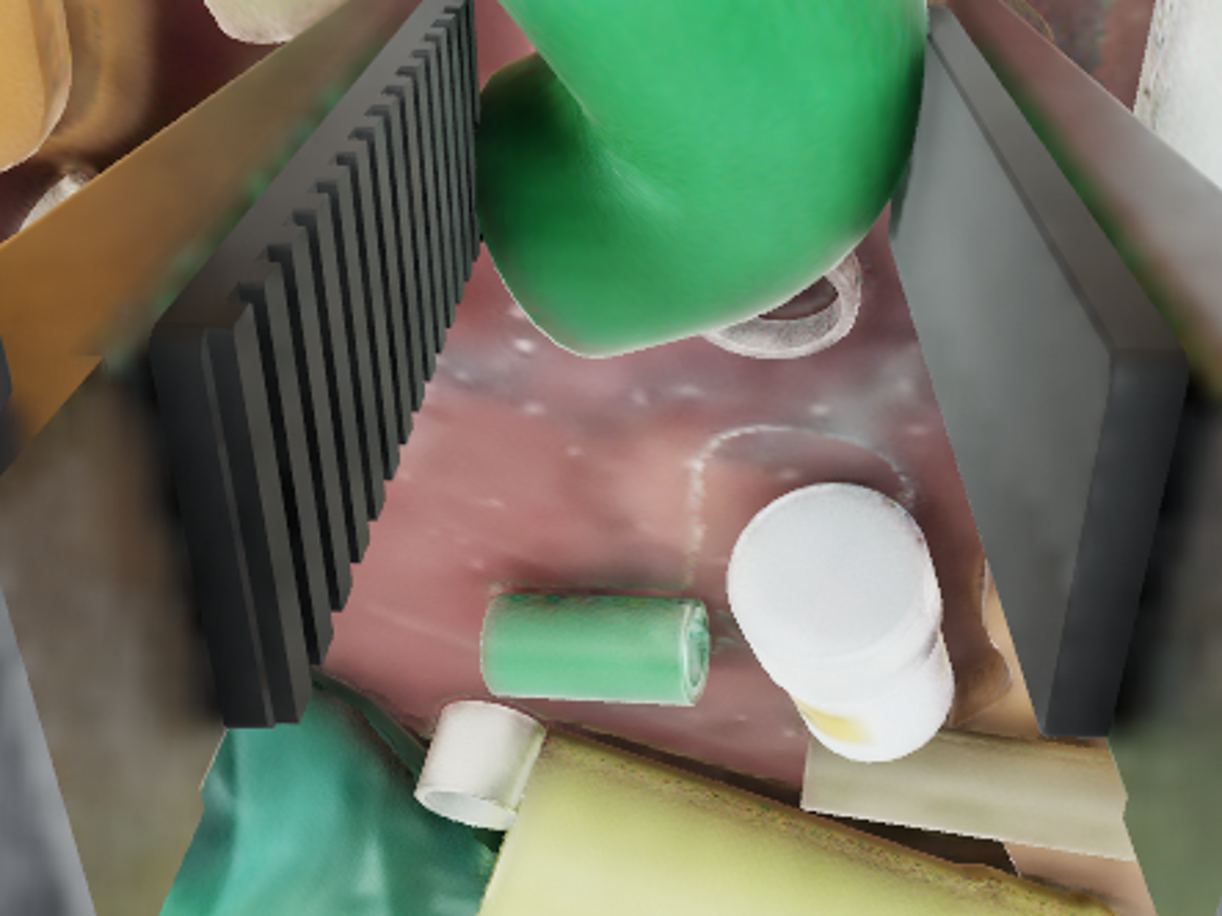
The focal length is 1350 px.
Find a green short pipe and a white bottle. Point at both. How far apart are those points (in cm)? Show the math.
Green short pipe: at (569, 655), depth: about 25.7 cm
White bottle: at (823, 613), depth: about 21.0 cm
Offset in the image plane: about 4.9 cm
Depth offset = 25.7 - 21.0 = 4.7 cm
Distance = sqrt(offset in the image plane^2 + depth offset^2) = sqrt(4.9^2 + 4.7^2) = 6.8 cm
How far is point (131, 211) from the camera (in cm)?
5.9
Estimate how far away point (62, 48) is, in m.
0.157
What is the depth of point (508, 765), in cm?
31.6
